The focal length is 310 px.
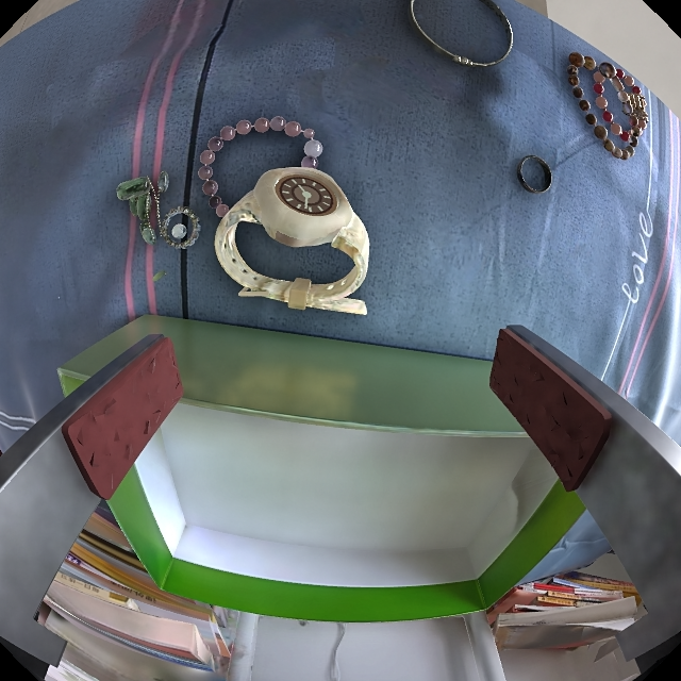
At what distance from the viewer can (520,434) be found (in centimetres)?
10.0

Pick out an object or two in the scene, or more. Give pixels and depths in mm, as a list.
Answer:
- thick book (148, 629): 136 mm
- cream wristwatch (286, 192): 112 mm
- green stone jewellery (144, 206): 131 mm
- brown bead bracelet (624, 154): 115 mm

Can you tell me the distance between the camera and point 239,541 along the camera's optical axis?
229mm

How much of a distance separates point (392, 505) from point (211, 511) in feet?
0.488

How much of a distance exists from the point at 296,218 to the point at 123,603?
0.300m

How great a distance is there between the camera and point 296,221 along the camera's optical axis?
0.106 meters

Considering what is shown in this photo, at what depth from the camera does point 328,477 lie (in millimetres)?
202

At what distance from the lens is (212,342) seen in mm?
139

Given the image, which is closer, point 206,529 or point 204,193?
point 204,193

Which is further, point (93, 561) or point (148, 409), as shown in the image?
point (93, 561)

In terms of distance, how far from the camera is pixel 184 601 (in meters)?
0.204

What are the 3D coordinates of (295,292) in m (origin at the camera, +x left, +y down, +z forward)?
(0.020, -0.021, 0.134)

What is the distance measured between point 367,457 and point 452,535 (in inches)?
5.57

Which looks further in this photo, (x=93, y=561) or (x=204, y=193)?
(x=93, y=561)

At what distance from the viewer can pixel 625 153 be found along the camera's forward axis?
11.4 cm

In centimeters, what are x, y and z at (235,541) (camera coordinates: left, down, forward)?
(9.3, 17.8, 22.8)

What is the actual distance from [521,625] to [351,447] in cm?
39.2

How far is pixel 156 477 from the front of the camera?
0.588 feet
